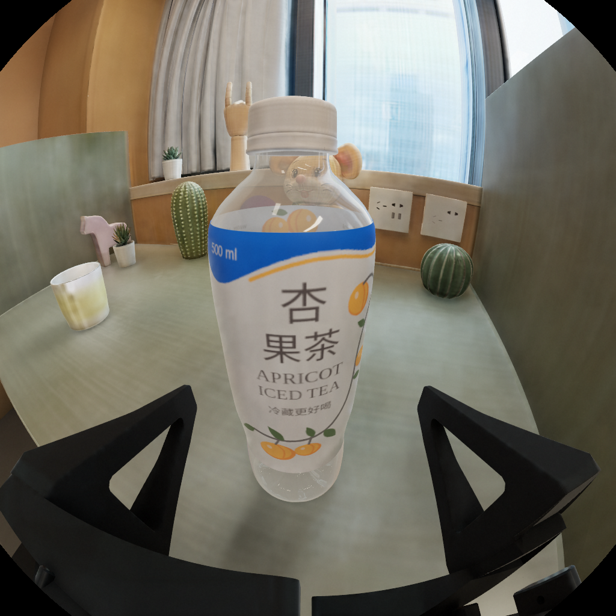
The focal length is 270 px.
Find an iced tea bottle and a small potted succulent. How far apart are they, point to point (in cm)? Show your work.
Iced tea bottle: at (278, 314), depth ≈ 7.6 cm
Small potted succulent: at (169, 168), depth ≈ 62.2 cm
Offset in the image plane ≈ 55.7 cm
Depth offset = 62.2 − 7.6 = 54.6 cm
Total distance = √(offset in the image plane² + depth offset²) = √(55.7² + 54.6²) = 78.0 cm
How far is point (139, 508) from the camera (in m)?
0.066
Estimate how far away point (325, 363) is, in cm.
8.8
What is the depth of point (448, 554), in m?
0.059
